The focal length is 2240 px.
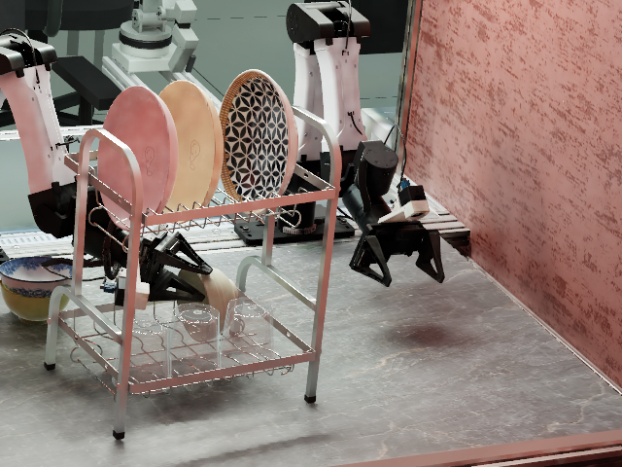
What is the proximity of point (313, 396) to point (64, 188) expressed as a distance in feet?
1.56

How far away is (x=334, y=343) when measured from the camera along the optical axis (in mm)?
3408

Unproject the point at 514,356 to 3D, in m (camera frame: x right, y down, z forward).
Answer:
(0.311, 0.188, 3.427)

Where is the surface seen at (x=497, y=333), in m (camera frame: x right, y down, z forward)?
(0.291, 0.156, 3.499)

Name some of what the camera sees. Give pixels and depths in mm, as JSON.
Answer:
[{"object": "silver dish rack", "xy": [308, 197], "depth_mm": 3061}]

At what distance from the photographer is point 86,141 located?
302.6cm

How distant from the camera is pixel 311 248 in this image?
3.74 m

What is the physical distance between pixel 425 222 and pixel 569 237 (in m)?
0.39

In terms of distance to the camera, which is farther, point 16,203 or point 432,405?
point 16,203

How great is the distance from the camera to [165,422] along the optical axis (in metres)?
3.12

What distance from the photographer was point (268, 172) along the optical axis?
315.6 centimetres

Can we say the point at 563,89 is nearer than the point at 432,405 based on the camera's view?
No

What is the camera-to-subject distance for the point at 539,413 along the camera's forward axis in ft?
10.69

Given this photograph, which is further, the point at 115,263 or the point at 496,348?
the point at 496,348

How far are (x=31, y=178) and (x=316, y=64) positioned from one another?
56.6 centimetres

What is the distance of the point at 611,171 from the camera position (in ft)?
11.27

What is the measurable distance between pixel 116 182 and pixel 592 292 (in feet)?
2.75

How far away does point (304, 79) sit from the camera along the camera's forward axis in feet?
11.93
